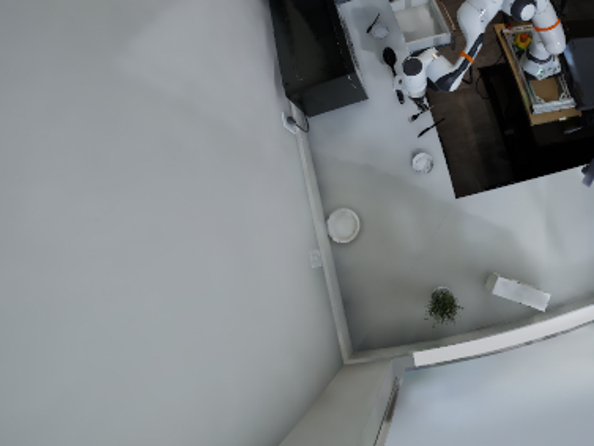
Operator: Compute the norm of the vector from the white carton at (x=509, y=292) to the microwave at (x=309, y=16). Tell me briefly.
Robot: Close to 1.42 metres.
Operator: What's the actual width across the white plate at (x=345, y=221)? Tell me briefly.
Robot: Looks like 0.15 metres.
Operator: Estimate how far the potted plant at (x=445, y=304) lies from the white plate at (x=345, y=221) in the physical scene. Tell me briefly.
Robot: About 0.58 metres.
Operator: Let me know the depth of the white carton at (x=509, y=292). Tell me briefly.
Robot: Around 1.10 metres.
